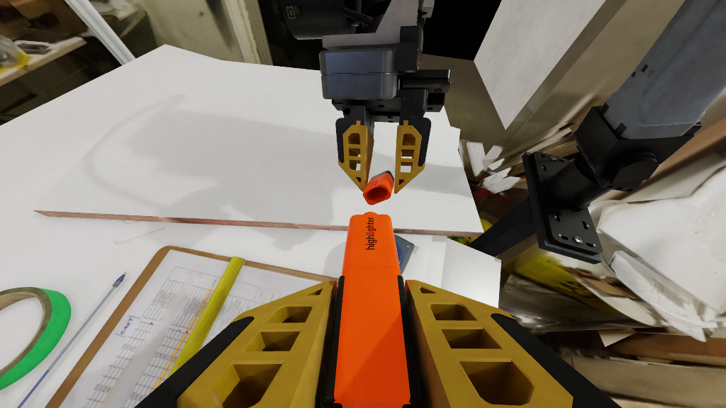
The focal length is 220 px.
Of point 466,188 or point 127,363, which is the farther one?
point 466,188

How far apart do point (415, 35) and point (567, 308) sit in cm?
120.5

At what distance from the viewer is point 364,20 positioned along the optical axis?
0.181m

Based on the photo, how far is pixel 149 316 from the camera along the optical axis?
23.0 cm

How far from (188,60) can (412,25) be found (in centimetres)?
57.8

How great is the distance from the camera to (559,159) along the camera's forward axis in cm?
41.2

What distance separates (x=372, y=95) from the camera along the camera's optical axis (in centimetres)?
11.8

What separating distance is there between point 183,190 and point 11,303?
18.6cm

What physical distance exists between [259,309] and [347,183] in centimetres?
27.2

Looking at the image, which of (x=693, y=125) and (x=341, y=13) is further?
(x=693, y=125)

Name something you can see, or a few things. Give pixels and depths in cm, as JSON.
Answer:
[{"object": "clipboard", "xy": [142, 323], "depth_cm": 22.6}, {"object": "orange highlighter", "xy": [371, 375], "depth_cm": 5.2}, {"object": "yellow tube", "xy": [200, 338], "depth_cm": 22.1}, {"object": "green tape roll", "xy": [35, 350], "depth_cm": 19.8}, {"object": "ballpoint pen", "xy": [48, 370], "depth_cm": 19.8}]

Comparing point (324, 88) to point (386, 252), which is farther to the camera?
point (324, 88)

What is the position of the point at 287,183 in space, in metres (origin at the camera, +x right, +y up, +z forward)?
(-0.112, 0.031, 0.321)

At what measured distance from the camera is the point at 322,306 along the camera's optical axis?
0.067 m

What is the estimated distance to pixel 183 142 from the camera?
342mm

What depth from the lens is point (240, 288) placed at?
0.252 metres

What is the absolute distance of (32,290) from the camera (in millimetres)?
220

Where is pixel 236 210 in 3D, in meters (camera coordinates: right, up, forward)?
(-0.169, -0.009, 0.289)
